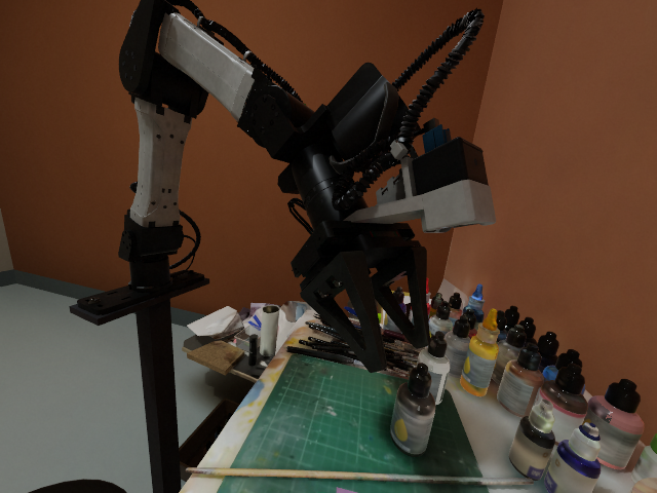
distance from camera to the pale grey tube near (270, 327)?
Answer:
about 95.6cm
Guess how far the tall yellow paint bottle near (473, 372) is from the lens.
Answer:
about 29.1cm
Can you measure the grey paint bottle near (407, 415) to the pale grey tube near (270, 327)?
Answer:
about 83.4cm
